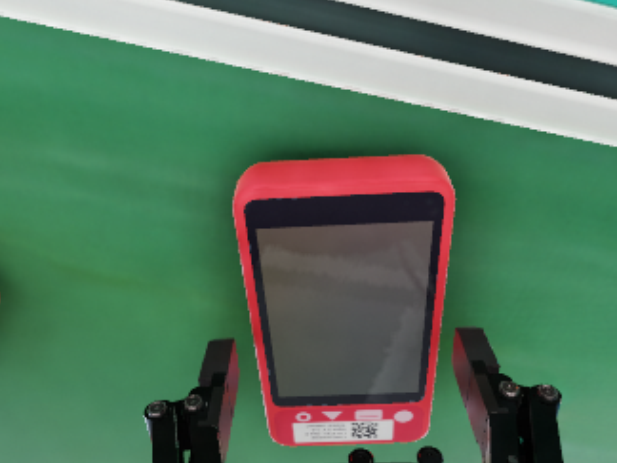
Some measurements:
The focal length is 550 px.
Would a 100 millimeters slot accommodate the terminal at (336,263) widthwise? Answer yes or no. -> Yes
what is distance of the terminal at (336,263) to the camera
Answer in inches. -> 6 inches
